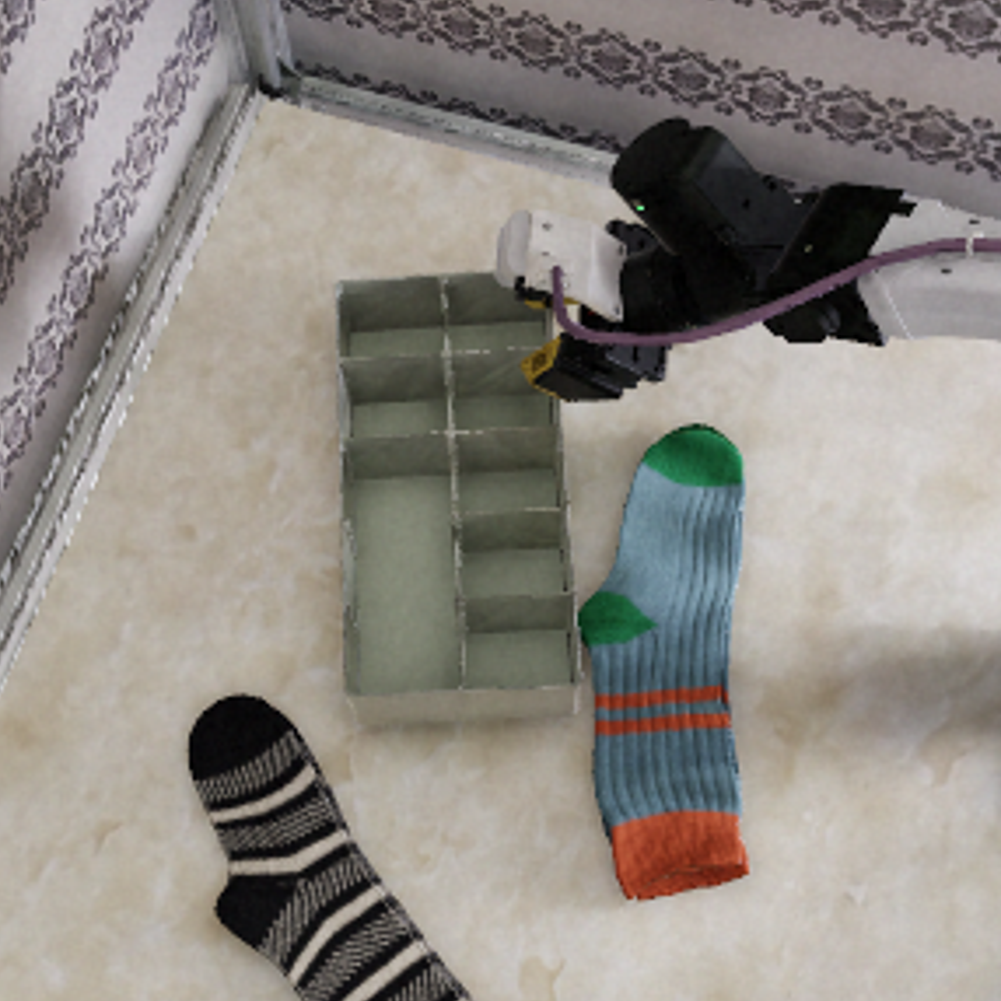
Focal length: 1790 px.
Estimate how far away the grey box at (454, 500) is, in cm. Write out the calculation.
True size ≈ 32.5 cm
Opposite edges: (444, 273), (464, 720)
Size in pixels = √((464 − 444)² + (720 − 273)²) = 447 px
Depth = focal length × true size / size in pixels = 1790 × 32.5 / 447 = 130.1 cm
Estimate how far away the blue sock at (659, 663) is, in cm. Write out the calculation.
True size ≈ 31.1 cm
Opposite edges: (659, 438), (659, 878)
Size in pixels = 878 − 438 = 440 px
Depth = focal length × true size / size in pixels = 1790 × 31.1 / 440 = 126.5 cm
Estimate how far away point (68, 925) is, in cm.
121.1
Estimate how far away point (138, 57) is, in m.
1.306
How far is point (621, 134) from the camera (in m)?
1.437
